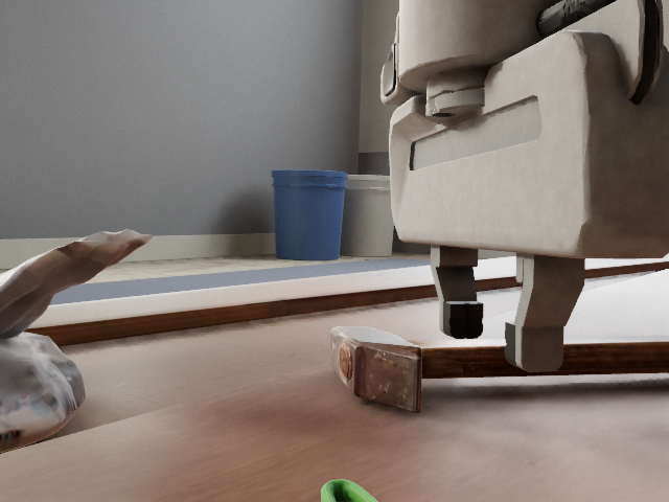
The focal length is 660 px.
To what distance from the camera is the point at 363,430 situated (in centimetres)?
24.5

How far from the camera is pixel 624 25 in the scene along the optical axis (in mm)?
200

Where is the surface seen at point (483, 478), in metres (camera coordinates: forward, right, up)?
(0.204, 0.046, -0.070)

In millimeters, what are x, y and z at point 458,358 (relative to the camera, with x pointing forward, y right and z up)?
(295, 55, -48)

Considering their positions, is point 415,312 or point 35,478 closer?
point 35,478

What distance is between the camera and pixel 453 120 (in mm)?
299

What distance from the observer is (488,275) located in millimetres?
1028

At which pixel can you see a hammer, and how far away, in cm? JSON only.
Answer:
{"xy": [358, 365], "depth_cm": 27.9}

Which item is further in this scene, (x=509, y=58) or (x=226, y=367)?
(x=226, y=367)

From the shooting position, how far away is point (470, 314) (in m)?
0.33

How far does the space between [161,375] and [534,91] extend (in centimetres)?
33.1

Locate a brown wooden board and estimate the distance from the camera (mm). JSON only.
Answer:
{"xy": [376, 289], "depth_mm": 813}

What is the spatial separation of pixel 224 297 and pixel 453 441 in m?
0.51

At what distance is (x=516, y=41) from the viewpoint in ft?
0.82

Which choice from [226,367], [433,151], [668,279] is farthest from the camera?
[668,279]

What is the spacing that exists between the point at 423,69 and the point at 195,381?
272 mm

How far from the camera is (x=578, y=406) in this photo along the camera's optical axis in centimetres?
28.2

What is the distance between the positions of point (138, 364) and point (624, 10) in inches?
15.88

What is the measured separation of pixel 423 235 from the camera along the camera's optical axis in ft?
1.11
